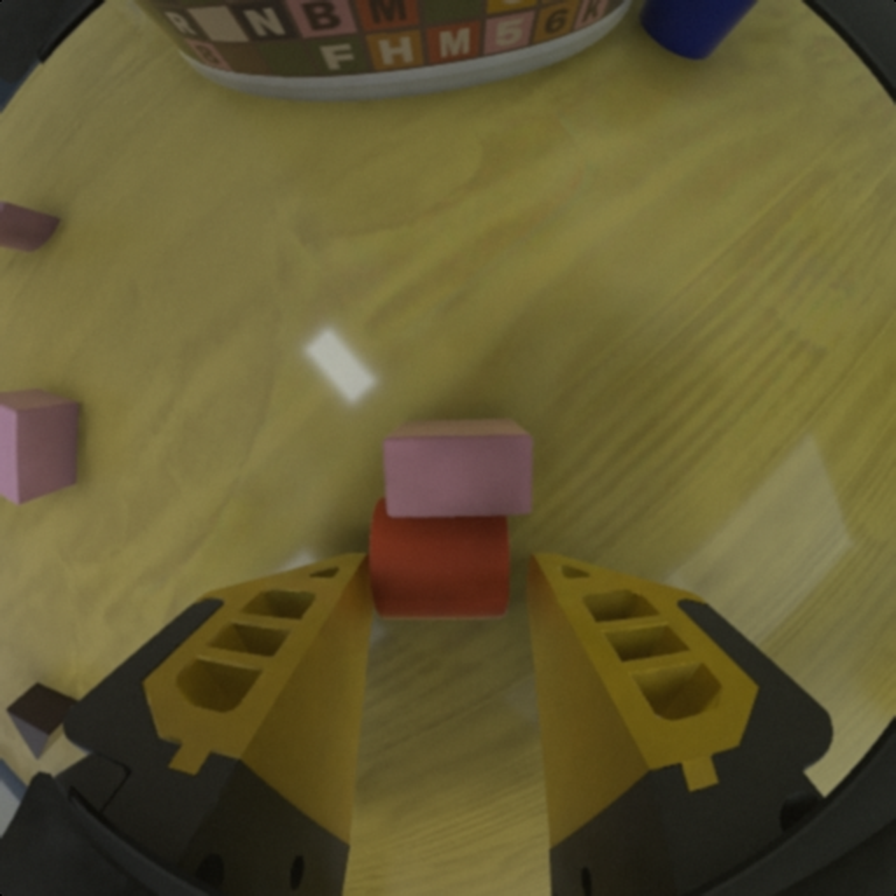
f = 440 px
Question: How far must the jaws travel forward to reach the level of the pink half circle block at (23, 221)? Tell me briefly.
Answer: About 1.5 inches along the axis.

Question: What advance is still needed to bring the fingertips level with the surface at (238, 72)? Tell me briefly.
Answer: The surface at (238, 72): 2.0 inches.

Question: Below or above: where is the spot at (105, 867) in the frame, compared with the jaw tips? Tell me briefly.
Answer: In the frame, the spot at (105, 867) is below the jaw tips.

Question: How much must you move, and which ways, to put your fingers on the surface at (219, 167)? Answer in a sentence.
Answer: Travel 2.6 inches to the left, 3.7 inches up and 2.2 inches forward.

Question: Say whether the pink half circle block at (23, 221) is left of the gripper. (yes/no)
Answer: yes

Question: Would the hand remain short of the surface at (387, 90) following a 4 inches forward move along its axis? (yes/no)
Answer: no

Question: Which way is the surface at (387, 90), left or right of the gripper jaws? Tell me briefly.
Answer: Left for the surface at (387, 90).

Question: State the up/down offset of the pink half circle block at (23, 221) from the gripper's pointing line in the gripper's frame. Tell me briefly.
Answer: The pink half circle block at (23, 221) is 3.8 inches up.

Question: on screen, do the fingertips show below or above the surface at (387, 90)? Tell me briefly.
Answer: In the 2D image, the fingertips are below the surface at (387, 90).

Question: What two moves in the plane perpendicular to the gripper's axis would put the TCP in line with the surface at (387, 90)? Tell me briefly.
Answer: Move 0.7 inches to the left and 4.3 inches up.

